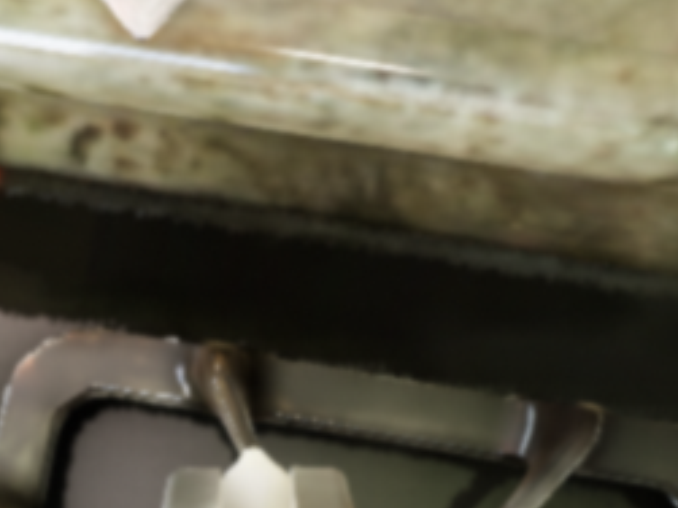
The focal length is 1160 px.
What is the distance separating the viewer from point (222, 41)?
216 mm

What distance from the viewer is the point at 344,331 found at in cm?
36.9

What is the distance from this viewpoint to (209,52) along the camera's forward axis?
0.712ft

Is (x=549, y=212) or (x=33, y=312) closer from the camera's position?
(x=33, y=312)

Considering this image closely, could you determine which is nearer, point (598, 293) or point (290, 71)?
point (290, 71)

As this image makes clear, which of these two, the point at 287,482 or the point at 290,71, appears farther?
the point at 290,71

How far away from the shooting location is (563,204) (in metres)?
0.39

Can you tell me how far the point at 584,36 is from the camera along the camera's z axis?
21.8 cm

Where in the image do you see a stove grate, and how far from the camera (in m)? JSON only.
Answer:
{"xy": [552, 455], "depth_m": 0.315}

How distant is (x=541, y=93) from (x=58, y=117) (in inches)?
8.36

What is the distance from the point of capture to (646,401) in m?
0.37

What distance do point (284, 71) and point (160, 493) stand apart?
0.583 ft

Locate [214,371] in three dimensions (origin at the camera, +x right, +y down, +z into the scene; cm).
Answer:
(-3.3, 3.1, 30.7)

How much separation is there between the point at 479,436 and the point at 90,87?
0.17 metres

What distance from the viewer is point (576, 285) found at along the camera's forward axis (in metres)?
0.38

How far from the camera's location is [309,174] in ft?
1.27

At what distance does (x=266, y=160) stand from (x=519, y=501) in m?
0.14

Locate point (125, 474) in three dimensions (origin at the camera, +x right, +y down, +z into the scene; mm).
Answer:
(-66, 68, 353)
